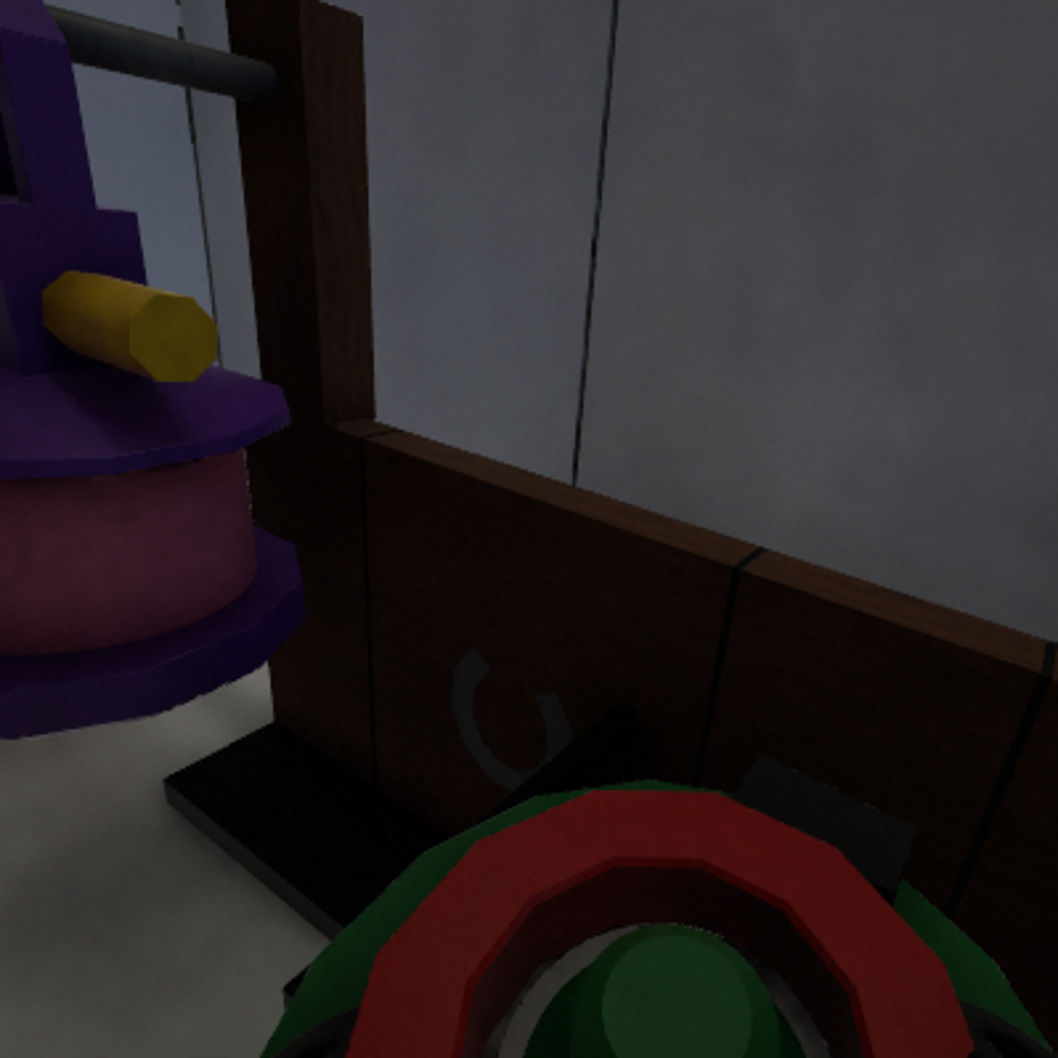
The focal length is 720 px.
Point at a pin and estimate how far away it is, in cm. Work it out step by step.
Pixel: (152, 351)
Endpoints: (42, 306), (217, 350)
Span in the image = √((217 − 42)² + (350 − 306)²) = 180 px
Real span ≈ 3.8 cm
Depth = focal length × real span ÷ span in the image = 720 × 3.8 ÷ 180 = 15.2 cm
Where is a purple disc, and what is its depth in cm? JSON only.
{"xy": [67, 682], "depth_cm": 15.9}
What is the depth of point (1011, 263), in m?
0.280
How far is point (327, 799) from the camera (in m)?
0.266
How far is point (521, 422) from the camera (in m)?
0.453
